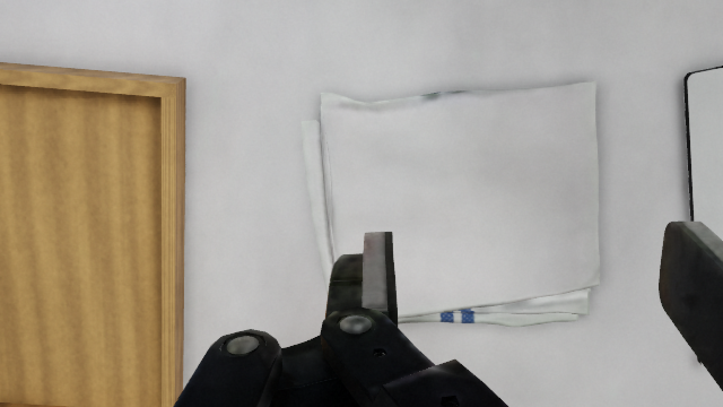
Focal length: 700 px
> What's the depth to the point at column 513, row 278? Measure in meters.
About 0.441m
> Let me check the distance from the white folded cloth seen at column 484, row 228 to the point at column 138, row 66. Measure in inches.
About 8.9in
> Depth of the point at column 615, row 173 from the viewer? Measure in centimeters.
About 42.8cm
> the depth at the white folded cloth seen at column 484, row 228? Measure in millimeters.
About 431mm
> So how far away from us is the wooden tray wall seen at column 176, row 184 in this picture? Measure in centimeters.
About 40.2cm
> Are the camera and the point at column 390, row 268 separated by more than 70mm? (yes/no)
Yes
